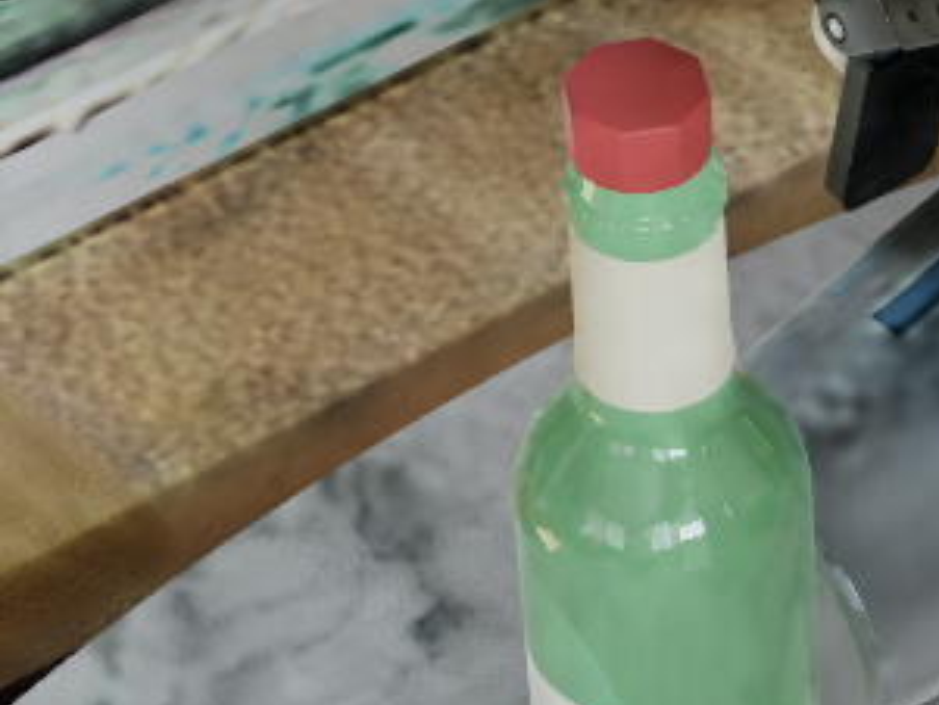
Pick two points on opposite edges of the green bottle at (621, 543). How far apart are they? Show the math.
Physical span ≈ 4.8 cm
Endpoints: (517, 551), (813, 529)
Apparent span = √((813 - 517)² + (551 - 529)²) = 297 px
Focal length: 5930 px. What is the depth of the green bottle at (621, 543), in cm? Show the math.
Depth = focal length · physical span / apparent span = 5930 · 4.8 / 297 = 95.8 cm
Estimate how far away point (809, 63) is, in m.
1.217
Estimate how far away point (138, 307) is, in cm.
116.6
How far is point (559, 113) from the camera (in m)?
1.205
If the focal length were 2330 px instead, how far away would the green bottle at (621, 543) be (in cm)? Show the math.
Depth = focal length · physical span / apparent span = 2330 · 4.8 / 297 = 37.7 cm
